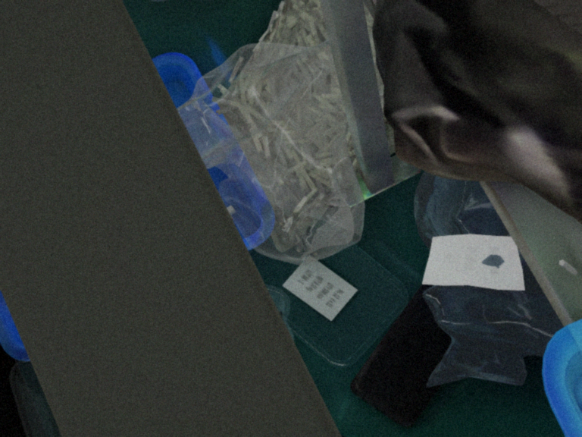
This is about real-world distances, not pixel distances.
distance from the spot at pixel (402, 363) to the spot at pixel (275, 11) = 43 cm
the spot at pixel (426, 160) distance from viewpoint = 117 cm
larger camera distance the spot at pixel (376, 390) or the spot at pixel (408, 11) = the spot at pixel (376, 390)
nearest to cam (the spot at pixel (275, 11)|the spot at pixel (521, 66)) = the spot at pixel (521, 66)
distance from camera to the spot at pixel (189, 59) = 168 cm
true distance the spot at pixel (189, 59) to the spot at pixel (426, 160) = 58 cm
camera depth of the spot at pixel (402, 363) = 155 cm
